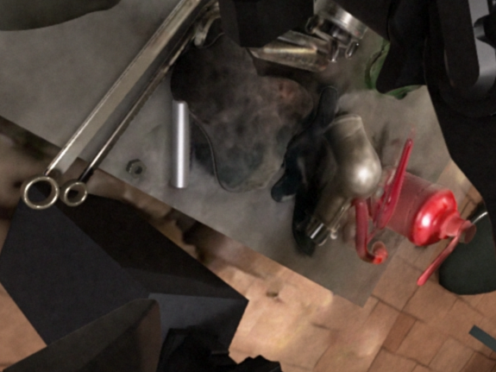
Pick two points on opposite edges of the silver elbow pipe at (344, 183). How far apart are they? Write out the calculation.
Actual span: about 13.2 cm
Edge pixels: (330, 235), (361, 121)
Span in pixels = sqrt((361 - 330)^2 + (235 - 121)^2) = 118 px
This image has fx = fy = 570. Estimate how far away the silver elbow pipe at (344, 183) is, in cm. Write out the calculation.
Depth = focal length * actual span / span in pixels = 570 * 13.2 / 118 = 63.8 cm
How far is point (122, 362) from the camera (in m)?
0.086
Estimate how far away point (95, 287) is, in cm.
61.2
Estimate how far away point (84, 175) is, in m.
0.447
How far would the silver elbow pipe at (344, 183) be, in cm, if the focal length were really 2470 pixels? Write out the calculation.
Depth = focal length * actual span / span in pixels = 2470 * 13.2 / 118 = 276.3 cm
